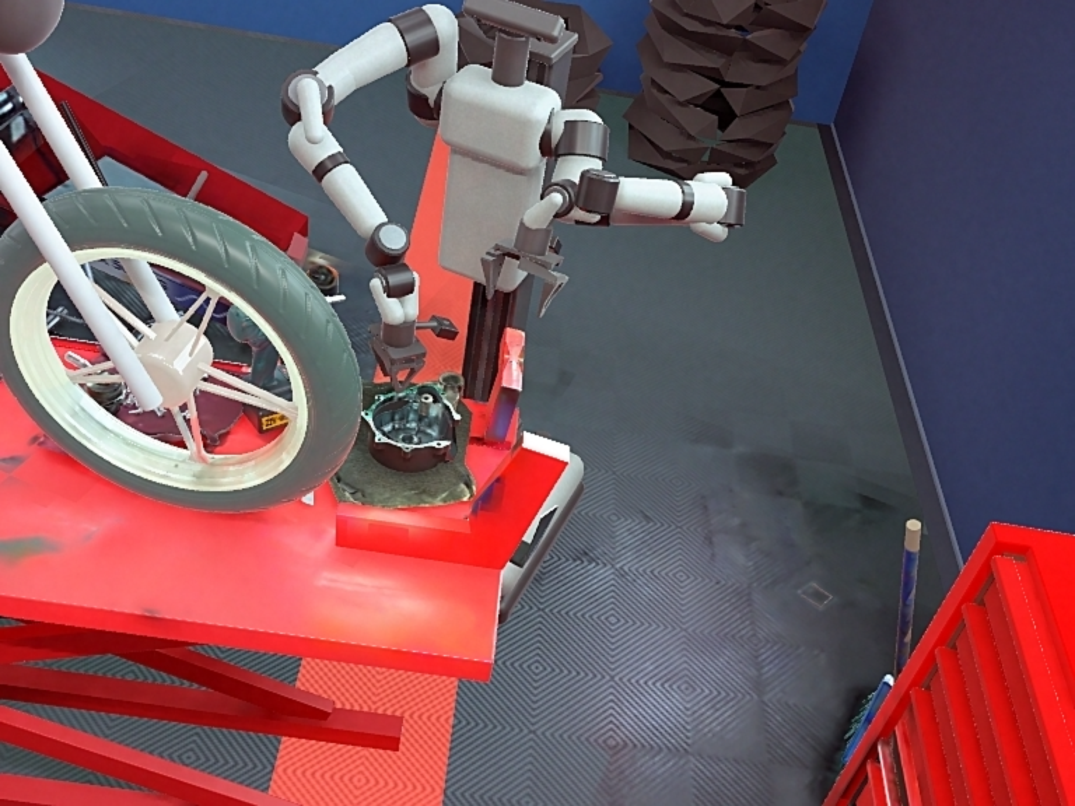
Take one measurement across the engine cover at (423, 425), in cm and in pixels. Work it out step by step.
True size: about 16.4 cm
Endpoints: (367, 444), (456, 414)
Size in the image = sqrt((456 - 367)^2 + (444 - 414)^2) = 94 px
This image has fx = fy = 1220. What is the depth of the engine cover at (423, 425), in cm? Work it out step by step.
Depth = focal length * true size / size in the image = 1220 * 16.4 / 94 = 212.9 cm
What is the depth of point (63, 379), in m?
1.877
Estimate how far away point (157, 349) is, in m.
1.754
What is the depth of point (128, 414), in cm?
212.1
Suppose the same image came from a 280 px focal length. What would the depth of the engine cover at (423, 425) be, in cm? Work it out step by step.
Depth = focal length * true size / size in the image = 280 * 16.4 / 94 = 48.9 cm
